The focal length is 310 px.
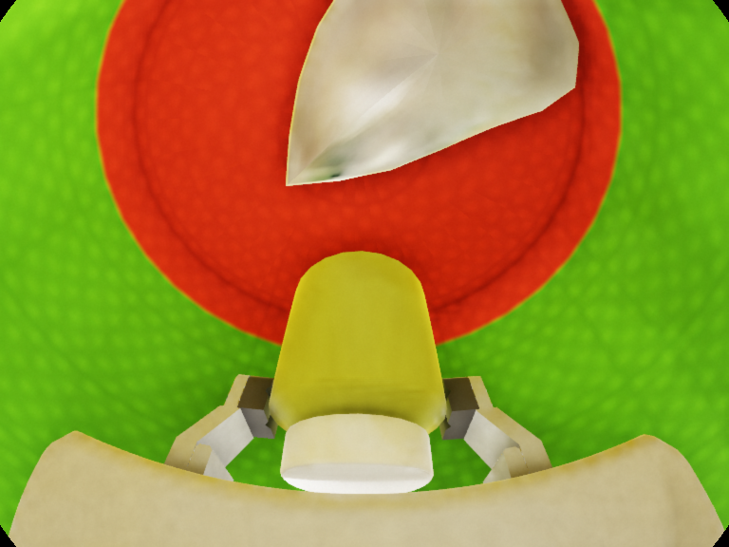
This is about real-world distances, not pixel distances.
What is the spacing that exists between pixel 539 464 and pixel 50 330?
18.9cm

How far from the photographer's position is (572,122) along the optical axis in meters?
0.108

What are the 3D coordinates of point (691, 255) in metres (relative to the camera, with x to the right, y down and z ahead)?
(0.130, -0.007, 0.071)

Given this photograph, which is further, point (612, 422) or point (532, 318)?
point (532, 318)

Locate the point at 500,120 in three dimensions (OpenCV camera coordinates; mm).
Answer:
(51, -57, 96)

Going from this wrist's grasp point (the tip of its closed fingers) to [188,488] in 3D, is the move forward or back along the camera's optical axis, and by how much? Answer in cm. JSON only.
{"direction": "back", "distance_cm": 5.6}

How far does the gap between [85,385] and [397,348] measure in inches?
5.55

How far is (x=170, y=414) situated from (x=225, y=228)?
10.1 centimetres

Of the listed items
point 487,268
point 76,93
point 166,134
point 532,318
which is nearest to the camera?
point 76,93

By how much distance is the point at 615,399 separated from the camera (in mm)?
98

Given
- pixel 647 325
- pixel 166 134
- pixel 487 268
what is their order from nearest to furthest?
pixel 647 325 < pixel 166 134 < pixel 487 268

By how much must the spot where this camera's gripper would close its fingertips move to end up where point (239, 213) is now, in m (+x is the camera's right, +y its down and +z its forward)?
(-0.059, -0.073, 0.033)

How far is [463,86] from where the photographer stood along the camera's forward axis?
0.085 m

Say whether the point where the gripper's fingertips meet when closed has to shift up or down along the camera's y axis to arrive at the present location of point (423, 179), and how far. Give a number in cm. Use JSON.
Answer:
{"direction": "up", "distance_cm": 8.5}

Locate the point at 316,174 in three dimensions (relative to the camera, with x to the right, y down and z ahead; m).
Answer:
(-0.018, -0.038, 0.111)

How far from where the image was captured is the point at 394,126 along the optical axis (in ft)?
0.313

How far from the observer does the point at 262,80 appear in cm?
10.2

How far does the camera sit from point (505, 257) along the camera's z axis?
157mm

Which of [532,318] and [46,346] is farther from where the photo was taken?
[532,318]

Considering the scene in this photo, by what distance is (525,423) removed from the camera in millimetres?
125

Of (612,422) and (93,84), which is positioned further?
(612,422)

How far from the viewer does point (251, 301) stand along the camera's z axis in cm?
17.3

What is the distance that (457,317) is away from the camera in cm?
17.0

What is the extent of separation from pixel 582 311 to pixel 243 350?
176 mm

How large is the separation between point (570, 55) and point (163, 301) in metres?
0.213

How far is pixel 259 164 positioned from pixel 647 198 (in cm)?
17.1

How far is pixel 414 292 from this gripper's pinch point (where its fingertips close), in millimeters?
43
